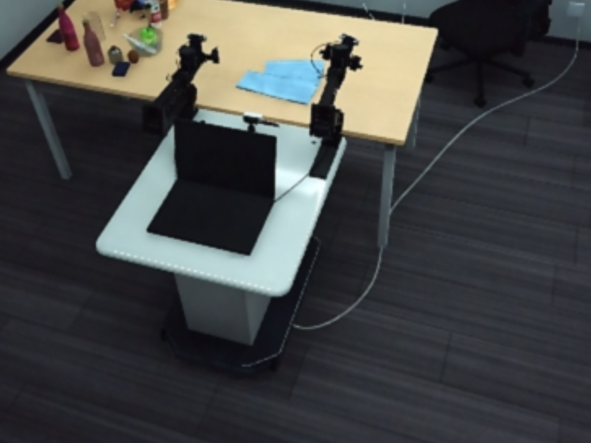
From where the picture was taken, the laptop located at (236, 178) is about 2.44 m away.
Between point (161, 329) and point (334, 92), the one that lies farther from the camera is point (161, 329).
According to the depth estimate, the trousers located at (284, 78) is 2.91 m from the camera.
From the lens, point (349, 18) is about 3.23 m away.
